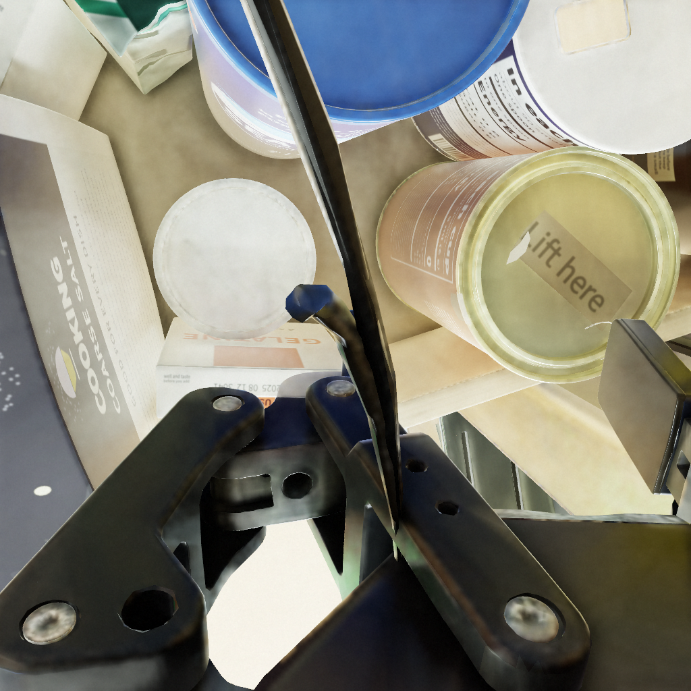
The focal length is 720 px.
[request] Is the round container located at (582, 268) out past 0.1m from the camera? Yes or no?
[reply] yes
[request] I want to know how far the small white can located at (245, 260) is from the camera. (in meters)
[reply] 0.288m
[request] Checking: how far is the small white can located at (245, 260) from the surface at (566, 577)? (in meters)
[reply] 0.221m
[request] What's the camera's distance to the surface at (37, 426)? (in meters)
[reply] 0.173m
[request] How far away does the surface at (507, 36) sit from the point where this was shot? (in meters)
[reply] 0.150m
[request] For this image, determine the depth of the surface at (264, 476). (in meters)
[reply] 0.120m
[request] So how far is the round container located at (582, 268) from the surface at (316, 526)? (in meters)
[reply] 0.155m
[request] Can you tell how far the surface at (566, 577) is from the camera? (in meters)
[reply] 0.086m
